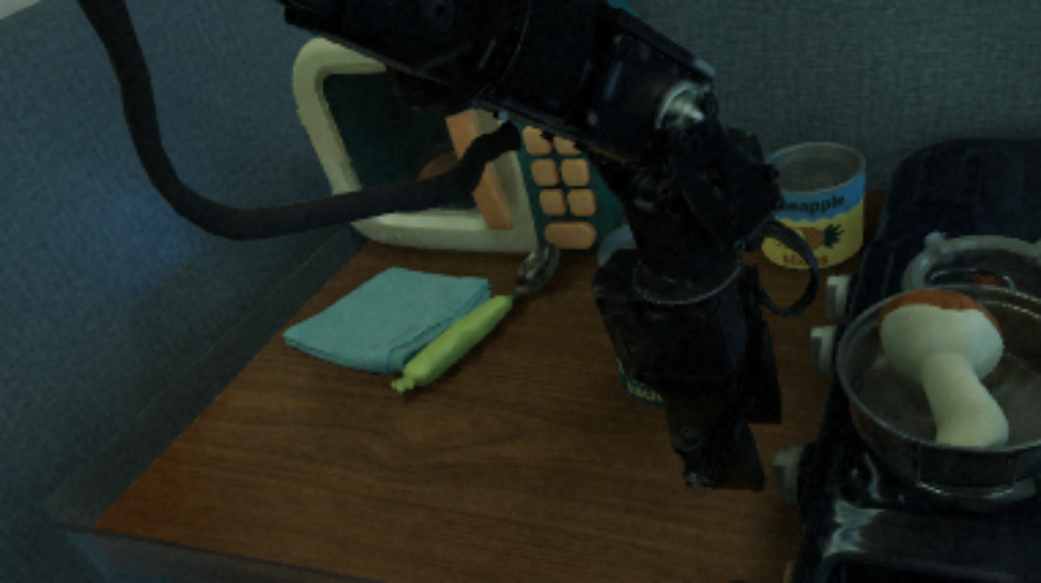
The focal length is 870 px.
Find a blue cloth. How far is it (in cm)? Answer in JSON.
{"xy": [387, 324], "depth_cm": 58.3}
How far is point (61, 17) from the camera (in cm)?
71.9
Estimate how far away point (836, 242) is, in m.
0.550
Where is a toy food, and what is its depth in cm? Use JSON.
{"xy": [924, 351], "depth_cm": 34.7}
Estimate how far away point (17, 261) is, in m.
0.602
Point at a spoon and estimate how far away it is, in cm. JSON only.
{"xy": [527, 277], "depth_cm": 59.8}
